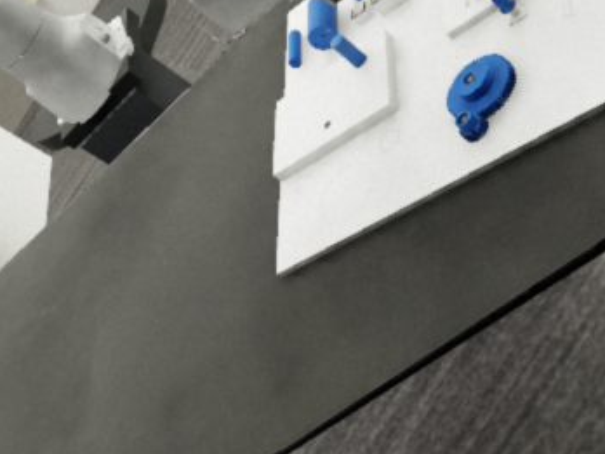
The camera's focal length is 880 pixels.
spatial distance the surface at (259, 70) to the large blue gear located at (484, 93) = 402 millimetres
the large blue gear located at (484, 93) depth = 717 millimetres
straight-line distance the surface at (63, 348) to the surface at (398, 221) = 528 millimetres
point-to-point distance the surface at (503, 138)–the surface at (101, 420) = 525 millimetres
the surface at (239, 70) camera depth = 1097 millimetres
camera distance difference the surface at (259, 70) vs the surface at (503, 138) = 361 millimetres
